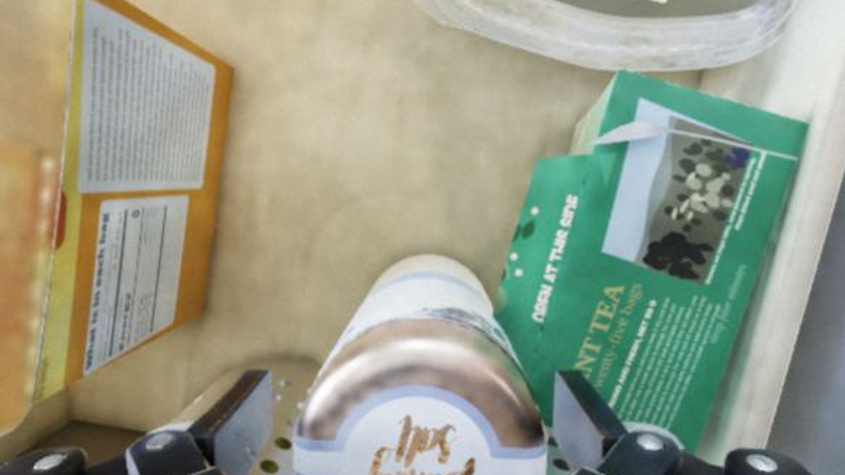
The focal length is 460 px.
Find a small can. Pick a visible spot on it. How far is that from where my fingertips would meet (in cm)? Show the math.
Where the fingertips would meet: pixel (414, 380), depth ≈ 15.2 cm
Small can: pixel (442, 455), depth ≈ 11.2 cm
Ahead = object depth - fingertip depth = 11.2 - 15.2 = -4.0 cm
Right of the fingertips ≈ 0.8 cm
Down from the fingertips ≈ 0.6 cm
Distance = √(ahead² + right² + down²) = √((-4.0)² + 0.8² + 0.6²) = 4.1 cm
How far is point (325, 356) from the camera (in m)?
0.26
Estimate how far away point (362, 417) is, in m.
0.11
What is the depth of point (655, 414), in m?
0.17
